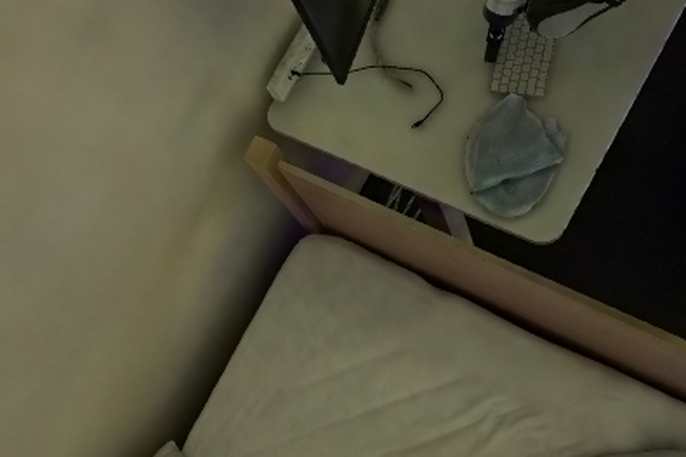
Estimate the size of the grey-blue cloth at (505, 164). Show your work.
True size ≈ 21.0 cm
Edges: (480, 202), (537, 118)
Apparent size = √((537 - 480)² + (202 - 118)²) = 102 px
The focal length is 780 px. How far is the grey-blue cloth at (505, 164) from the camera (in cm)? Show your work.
Depth = focal length × true size / apparent size = 780 × 21.0 / 102 = 160.6 cm
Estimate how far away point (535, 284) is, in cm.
151.8
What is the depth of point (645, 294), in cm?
238.2
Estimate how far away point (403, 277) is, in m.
1.957
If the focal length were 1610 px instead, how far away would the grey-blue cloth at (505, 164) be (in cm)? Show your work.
Depth = focal length × true size / apparent size = 1610 × 21.0 / 102 = 331.5 cm
